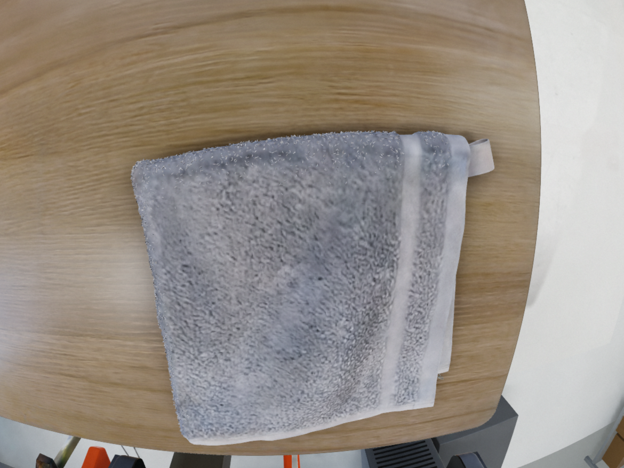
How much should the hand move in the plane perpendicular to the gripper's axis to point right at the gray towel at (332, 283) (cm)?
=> 1.9 to the right, then 2.9 up
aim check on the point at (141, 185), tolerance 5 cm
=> No.
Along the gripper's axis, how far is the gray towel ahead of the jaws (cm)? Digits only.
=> 7.9
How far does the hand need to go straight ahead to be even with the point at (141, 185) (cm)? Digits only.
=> 7.6
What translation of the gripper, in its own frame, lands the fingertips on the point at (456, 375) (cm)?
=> 12.2 to the right, then 5.6 down, then 10.9 forward
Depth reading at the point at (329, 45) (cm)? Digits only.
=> 15.5
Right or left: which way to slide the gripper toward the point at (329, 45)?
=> right
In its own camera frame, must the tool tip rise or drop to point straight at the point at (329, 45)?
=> up
